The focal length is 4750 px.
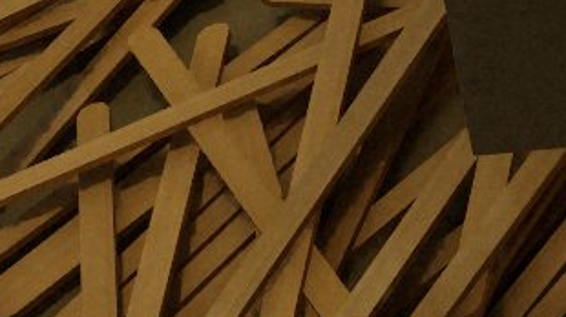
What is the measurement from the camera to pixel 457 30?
1.938 feet

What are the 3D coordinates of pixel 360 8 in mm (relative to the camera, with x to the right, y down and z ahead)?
(12, -24, 759)

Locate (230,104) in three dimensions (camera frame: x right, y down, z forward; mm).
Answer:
(-8, -9, 754)

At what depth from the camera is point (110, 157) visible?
0.75 m

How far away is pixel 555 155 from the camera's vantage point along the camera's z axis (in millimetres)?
711

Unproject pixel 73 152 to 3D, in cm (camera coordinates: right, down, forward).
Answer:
(-3.3, -0.1, 75.7)

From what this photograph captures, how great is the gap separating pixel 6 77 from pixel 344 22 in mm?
68

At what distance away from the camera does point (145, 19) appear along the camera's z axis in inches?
31.16

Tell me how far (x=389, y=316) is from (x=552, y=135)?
118mm

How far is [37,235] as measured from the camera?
2.495 ft

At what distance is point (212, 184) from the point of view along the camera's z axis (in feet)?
2.46

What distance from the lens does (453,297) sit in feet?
2.26

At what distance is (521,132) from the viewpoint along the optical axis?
595mm

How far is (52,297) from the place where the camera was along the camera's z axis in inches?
29.34

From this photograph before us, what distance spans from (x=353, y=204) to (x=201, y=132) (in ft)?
0.11

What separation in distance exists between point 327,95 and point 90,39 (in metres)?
0.06
